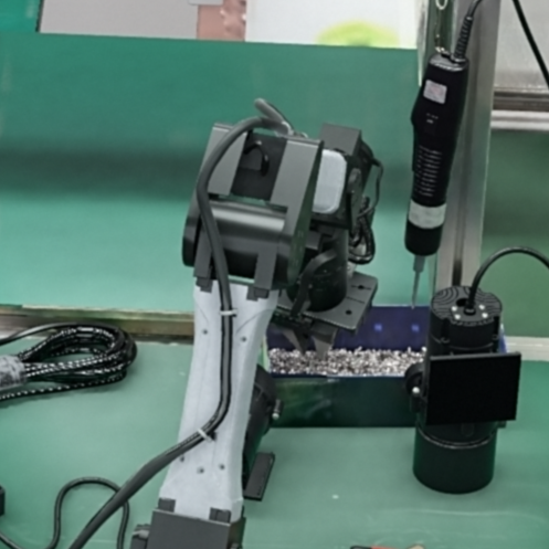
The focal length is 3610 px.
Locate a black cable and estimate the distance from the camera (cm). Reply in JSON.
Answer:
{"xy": [67, 487], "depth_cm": 323.8}

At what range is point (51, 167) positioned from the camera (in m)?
3.656

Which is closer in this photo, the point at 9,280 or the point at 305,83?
the point at 9,280

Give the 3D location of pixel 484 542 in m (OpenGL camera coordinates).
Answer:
(0.186, -0.238, -3.204)

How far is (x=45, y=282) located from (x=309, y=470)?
357 mm

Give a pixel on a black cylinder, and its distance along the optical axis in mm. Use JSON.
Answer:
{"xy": [474, 462], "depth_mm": 3247}

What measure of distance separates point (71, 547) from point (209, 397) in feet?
0.544

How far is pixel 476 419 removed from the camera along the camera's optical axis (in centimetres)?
320.5

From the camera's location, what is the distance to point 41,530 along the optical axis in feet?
10.471

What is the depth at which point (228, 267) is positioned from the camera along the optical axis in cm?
294.4

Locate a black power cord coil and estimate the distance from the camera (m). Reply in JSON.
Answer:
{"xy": [92, 369], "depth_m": 3.371}

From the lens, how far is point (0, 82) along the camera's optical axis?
379.9 centimetres

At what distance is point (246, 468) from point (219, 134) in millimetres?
366

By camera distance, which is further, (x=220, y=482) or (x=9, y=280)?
(x=9, y=280)

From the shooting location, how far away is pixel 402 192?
3642 mm

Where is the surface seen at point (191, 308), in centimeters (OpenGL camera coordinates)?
(-7.9, -3.3, -344.4)

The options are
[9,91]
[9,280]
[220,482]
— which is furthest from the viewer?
[9,91]

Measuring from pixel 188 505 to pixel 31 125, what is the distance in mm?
868

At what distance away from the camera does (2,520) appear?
320.2 cm

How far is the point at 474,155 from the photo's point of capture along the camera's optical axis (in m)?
3.335
